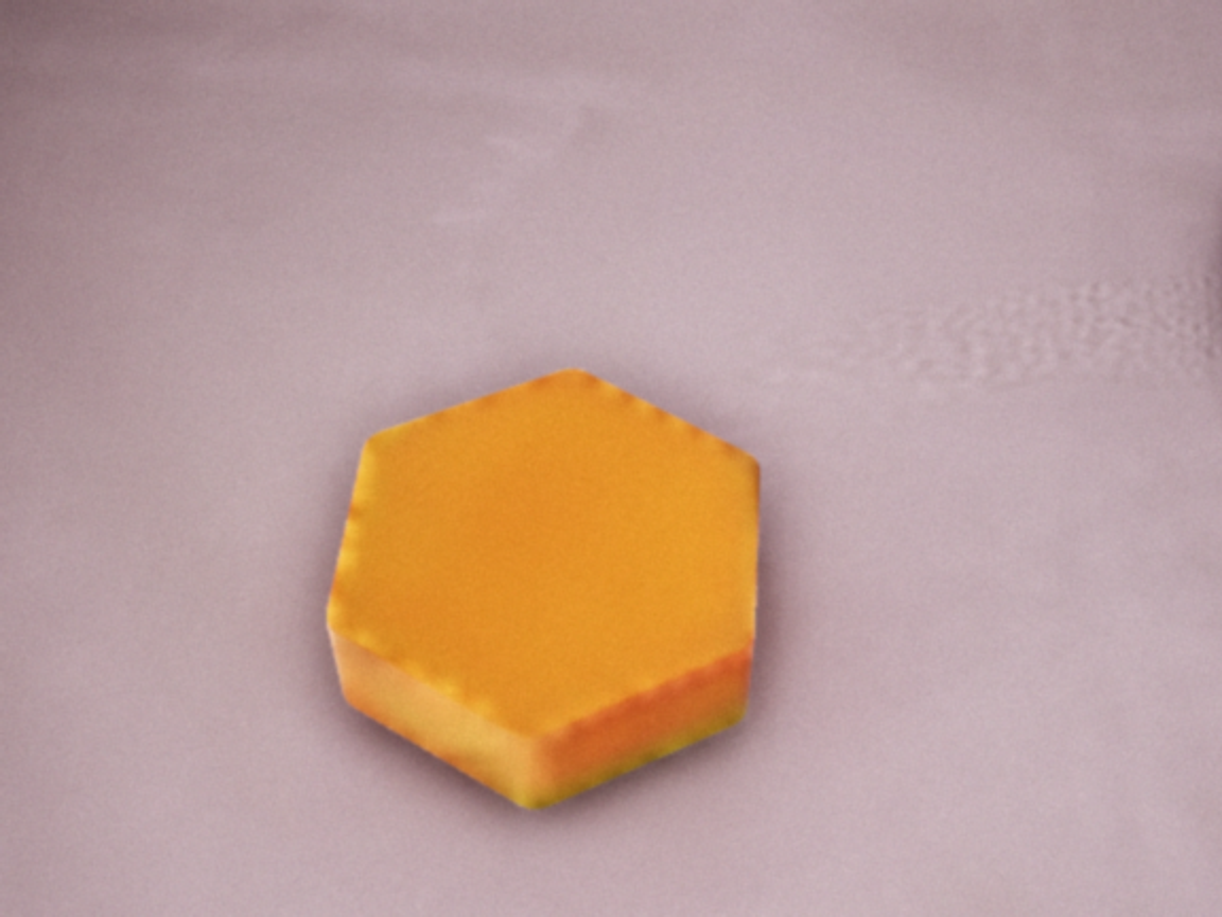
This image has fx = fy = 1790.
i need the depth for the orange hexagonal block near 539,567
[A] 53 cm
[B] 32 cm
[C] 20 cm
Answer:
[C] 20 cm
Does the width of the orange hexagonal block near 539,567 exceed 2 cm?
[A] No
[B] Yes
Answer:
[B] Yes
